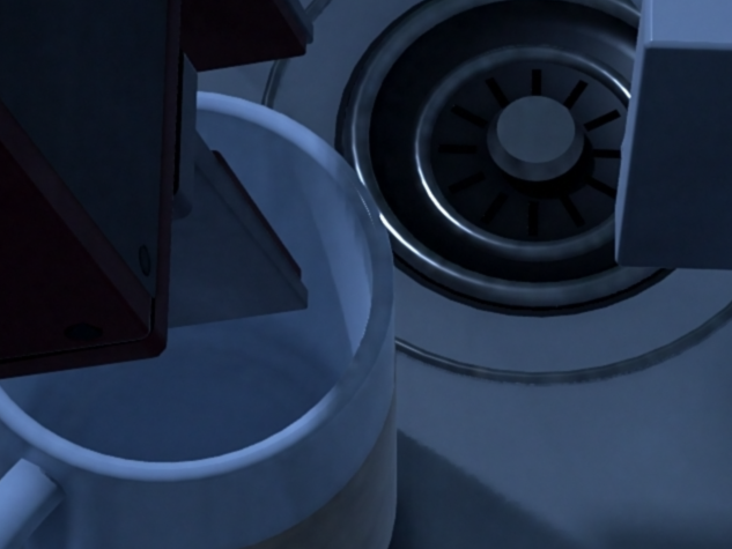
Please compute the straight-line distance between the spot at x=311, y=46 and the spot at x=330, y=257. In m, please. 0.111 m.
Please compute the straight-line distance between the spot at x=301, y=249 and the spot at x=485, y=462. In m, please. 0.071 m.
Please compute the straight-line distance between the spot at x=375, y=502 and the spot at x=488, y=249. In m, please. 0.097 m.
